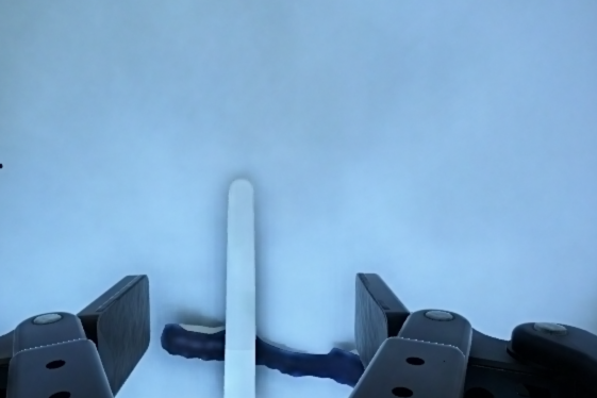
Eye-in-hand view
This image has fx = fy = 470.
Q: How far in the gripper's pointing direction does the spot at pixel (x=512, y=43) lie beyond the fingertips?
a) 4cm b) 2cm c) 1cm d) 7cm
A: a
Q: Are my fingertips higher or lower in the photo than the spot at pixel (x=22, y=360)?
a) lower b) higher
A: b
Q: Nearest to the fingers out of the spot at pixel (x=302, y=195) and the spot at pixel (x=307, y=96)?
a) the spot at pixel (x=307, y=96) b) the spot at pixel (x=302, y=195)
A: b
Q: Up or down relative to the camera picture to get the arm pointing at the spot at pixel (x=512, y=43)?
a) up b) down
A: a
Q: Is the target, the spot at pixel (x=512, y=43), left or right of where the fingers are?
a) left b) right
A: b
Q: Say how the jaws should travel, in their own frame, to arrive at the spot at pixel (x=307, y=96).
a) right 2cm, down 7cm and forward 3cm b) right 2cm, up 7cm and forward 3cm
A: b
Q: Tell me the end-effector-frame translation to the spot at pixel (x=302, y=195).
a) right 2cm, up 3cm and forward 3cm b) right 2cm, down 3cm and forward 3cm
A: a
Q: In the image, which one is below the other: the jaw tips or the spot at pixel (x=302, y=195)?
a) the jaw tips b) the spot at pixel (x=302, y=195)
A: a
